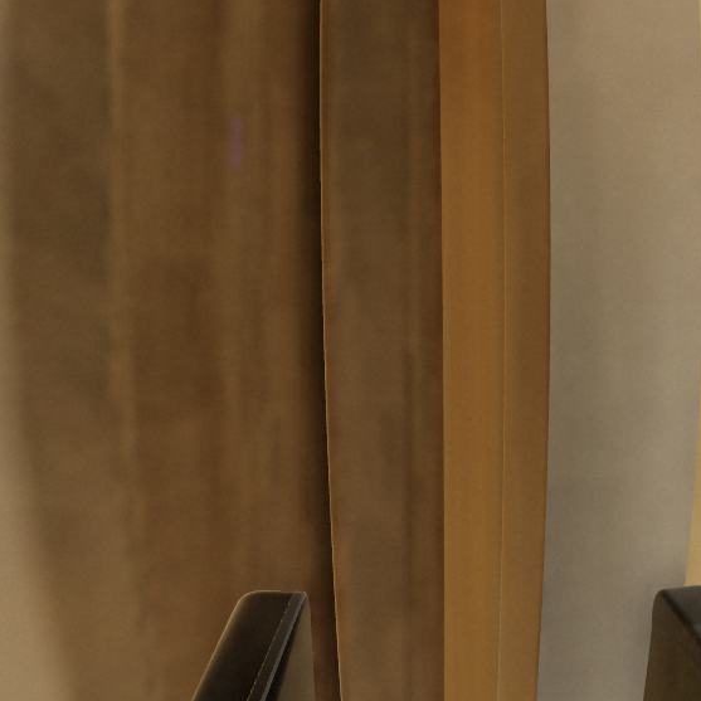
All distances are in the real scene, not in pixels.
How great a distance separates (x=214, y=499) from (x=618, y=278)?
7.2cm

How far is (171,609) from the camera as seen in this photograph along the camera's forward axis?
118 mm

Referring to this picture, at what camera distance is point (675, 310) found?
0.287 ft

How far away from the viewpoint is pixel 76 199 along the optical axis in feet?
0.350

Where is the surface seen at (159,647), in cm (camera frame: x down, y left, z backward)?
(4.7, 3.1, -11.7)

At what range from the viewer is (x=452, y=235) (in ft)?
0.484

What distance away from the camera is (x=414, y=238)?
0.113 metres

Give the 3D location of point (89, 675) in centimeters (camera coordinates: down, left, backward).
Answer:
(5.2, 4.3, -11.6)

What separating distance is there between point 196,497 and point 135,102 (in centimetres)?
6.1

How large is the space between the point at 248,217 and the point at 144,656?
72 mm

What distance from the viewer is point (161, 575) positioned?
4.60 inches

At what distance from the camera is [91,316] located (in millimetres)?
109

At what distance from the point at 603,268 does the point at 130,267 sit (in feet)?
0.215

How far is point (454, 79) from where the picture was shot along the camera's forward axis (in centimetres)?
14.0

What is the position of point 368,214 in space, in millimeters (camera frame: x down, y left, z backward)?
(-20, -2, -111)

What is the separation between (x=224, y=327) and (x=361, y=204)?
1.16 inches

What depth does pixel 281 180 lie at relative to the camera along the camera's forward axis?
12.2 cm
